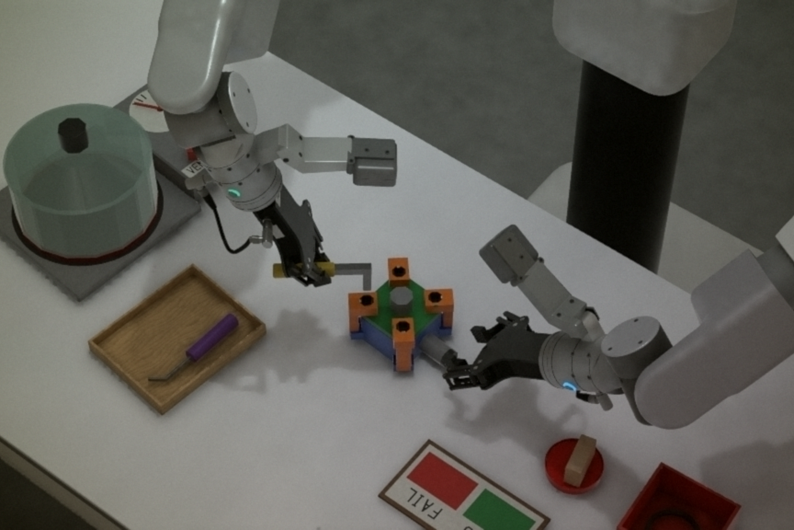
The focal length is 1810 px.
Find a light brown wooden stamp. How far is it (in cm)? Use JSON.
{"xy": [574, 464], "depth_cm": 182.9}
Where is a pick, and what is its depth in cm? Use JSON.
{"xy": [212, 335], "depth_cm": 194.2}
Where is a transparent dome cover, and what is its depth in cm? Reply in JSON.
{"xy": [106, 206], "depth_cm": 195.1}
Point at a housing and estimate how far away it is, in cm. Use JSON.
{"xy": [407, 346], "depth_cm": 190.1}
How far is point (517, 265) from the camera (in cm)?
172.3
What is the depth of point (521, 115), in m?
3.181
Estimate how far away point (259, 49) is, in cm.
172.5
